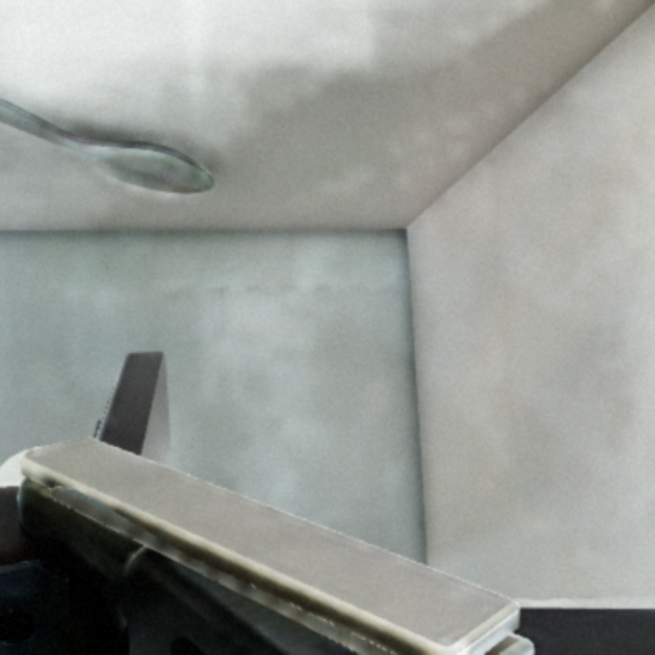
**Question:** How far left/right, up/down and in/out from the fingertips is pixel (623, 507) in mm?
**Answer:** right 82 mm, then down 87 mm, then forward 92 mm

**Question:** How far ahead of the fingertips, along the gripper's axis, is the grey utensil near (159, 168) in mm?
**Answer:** about 223 mm

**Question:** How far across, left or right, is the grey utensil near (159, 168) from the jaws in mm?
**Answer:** left 67 mm

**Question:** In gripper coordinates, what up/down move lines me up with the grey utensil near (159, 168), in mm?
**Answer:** down 14 mm

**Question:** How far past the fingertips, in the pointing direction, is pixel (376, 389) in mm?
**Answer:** about 289 mm

